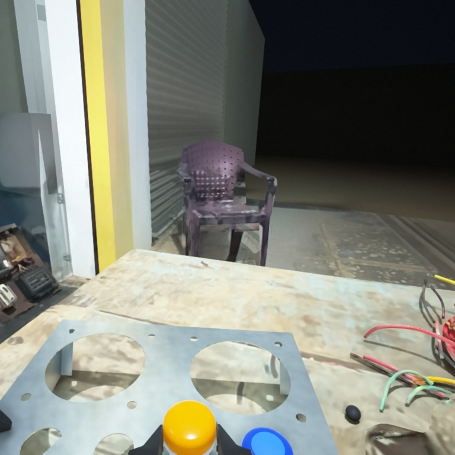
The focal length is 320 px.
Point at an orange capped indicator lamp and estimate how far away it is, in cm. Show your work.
Location: (189, 431)
Edges: (162, 427), (216, 427)
Size in the image = 216 − 162 = 54 px
Actual size ≈ 2.7 cm
Distance from the camera = focal length × actual size / size in the image = 320 × 2.7 / 54 = 16.0 cm
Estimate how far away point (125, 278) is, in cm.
50.3
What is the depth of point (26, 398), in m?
0.240
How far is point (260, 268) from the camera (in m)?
0.548
